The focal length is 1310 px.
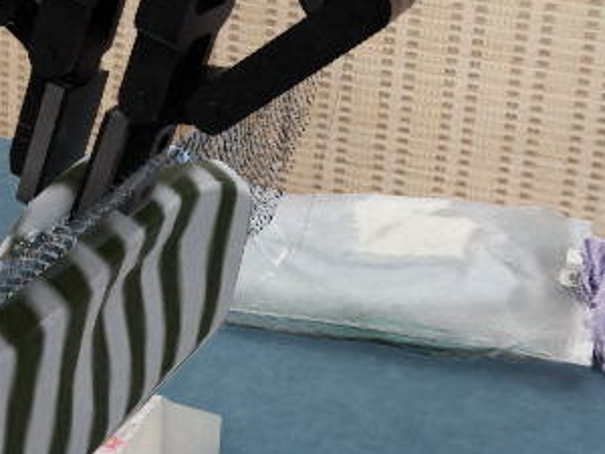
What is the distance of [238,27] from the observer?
1327 millimetres

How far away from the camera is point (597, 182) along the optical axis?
1.252 meters

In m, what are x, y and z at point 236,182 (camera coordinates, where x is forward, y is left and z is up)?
(0.385, 0.019, 0.013)

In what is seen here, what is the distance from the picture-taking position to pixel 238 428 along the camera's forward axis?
2.251ft

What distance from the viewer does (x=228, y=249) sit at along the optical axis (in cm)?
39.6

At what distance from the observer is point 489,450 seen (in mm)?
686

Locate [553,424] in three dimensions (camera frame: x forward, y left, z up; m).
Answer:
(0.714, -0.134, -0.105)

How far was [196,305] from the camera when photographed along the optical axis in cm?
39.1

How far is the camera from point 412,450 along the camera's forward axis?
0.680 meters

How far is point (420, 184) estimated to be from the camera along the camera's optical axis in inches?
51.81

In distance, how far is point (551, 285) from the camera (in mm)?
815

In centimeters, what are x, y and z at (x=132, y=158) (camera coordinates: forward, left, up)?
(33.1, 4.3, 1.7)

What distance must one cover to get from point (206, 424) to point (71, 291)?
1.099ft
